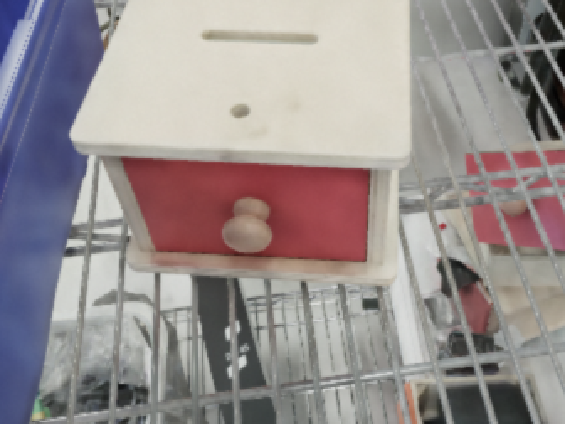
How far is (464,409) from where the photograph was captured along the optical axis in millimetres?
678

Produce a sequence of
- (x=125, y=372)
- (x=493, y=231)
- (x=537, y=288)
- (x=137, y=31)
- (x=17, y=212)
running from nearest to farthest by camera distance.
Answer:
(x=17, y=212) < (x=137, y=31) < (x=493, y=231) < (x=537, y=288) < (x=125, y=372)

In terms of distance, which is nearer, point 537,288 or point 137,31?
point 137,31

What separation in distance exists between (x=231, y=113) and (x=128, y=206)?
8.2cm

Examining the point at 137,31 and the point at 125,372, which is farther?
the point at 125,372

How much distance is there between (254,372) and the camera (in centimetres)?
84.2

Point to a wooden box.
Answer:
(311, 145)

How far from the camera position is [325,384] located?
1.135 feet

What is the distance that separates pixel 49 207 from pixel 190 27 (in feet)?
0.386

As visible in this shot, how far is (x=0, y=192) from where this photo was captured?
26.8 centimetres

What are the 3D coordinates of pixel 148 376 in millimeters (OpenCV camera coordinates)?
(-160, 196, 860)

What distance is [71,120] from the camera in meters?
0.390

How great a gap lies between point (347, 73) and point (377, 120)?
0.110 ft

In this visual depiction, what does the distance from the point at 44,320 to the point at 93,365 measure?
538 millimetres

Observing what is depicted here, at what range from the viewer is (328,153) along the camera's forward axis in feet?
0.935

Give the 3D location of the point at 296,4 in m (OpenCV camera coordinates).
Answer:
(0.007, -0.110, 0.346)

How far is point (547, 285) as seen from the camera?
2.321 feet

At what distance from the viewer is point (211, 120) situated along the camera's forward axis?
0.300 meters
